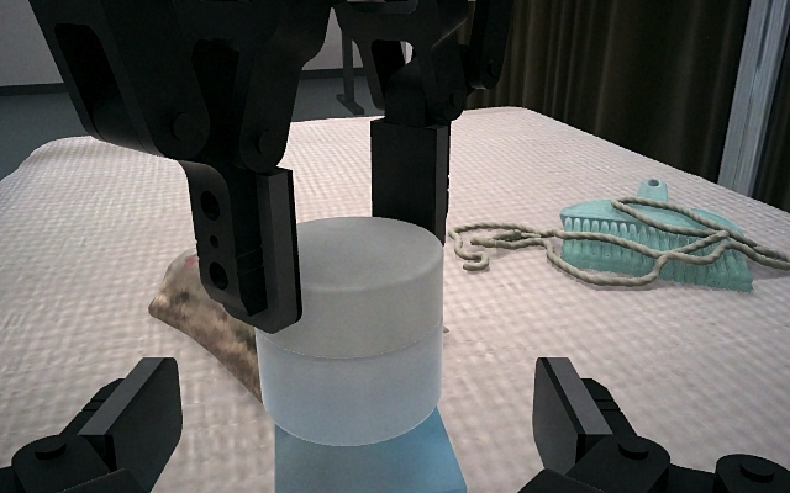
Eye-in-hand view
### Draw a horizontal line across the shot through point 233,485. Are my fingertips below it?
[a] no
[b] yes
[a]

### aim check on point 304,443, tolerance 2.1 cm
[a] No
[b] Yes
[a]

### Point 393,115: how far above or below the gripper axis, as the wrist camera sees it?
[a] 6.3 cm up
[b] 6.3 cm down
[a]

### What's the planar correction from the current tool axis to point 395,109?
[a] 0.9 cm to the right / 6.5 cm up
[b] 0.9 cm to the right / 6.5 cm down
[a]

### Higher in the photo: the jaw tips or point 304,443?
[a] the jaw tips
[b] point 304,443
[a]

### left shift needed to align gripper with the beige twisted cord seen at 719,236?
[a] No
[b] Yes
[a]

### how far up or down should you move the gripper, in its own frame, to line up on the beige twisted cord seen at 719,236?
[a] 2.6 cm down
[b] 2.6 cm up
[a]

